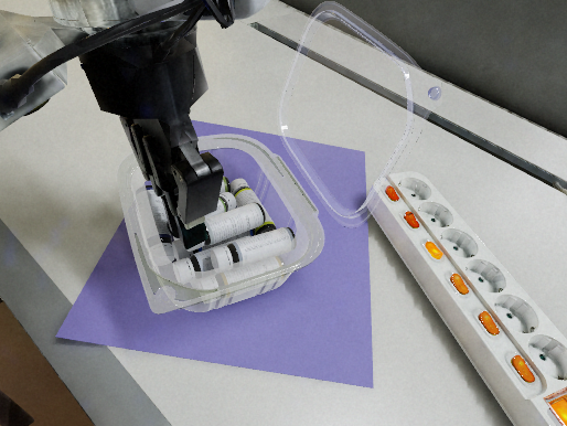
From where the picture was taken, the white power strip near (544, 368) is about 34.2 centimetres away.
The depth at the clear plastic container near (356, 105) is 33.5 centimetres.
When the bottle near (252, 220) and the spot at pixel (335, 223) are compared by camera distance, the farther is the spot at pixel (335, 223).
